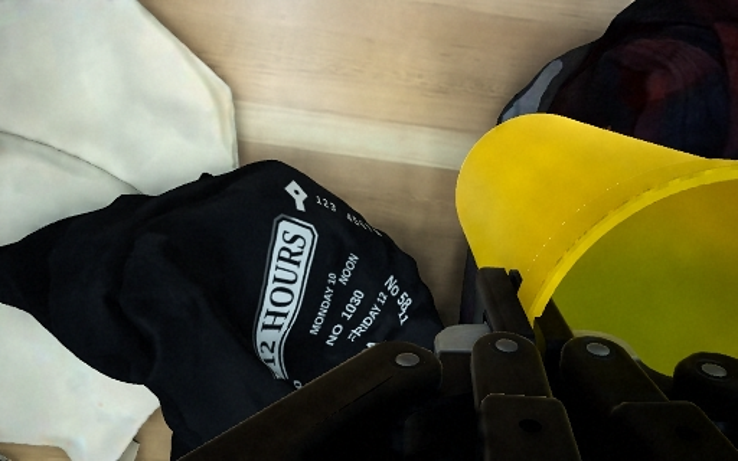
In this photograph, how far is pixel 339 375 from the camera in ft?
0.36

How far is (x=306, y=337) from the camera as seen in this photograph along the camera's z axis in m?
0.41

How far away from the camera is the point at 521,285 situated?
0.493 ft

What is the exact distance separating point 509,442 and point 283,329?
318mm

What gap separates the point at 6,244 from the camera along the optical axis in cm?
44.0

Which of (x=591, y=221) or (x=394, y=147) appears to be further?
(x=394, y=147)

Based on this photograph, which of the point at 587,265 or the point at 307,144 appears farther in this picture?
the point at 307,144

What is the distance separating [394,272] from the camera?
415 mm

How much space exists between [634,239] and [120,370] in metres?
0.32

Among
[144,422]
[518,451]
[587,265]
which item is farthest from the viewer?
[144,422]

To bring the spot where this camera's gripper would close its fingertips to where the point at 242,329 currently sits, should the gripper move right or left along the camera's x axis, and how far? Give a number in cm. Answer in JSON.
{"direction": "left", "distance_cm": 10.4}

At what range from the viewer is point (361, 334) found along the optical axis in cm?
41.4

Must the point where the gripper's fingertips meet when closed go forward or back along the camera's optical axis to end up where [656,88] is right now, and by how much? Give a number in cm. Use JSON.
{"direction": "forward", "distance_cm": 14.9}

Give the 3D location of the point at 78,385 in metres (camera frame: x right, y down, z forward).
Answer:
(-0.211, 0.112, 0.488)

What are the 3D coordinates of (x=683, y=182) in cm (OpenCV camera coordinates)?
(6.1, -0.9, 13.0)

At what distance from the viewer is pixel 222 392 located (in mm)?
355

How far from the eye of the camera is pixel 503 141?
23.0 cm

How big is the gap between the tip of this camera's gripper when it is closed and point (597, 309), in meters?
0.08

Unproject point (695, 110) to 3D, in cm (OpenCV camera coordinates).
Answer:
(15.6, -5.8, 32.2)

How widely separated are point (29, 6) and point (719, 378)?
423 mm

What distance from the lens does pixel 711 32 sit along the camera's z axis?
333 millimetres

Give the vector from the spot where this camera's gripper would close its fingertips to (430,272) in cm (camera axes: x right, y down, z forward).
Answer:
(1.2, 1.3, 32.6)

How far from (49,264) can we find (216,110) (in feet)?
0.45

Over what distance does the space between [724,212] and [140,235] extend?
26.8 cm

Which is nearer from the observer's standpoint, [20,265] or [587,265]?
[587,265]

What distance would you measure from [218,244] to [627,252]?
214 mm

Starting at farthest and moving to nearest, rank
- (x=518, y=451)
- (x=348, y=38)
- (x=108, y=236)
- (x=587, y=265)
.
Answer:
(x=348, y=38)
(x=108, y=236)
(x=587, y=265)
(x=518, y=451)
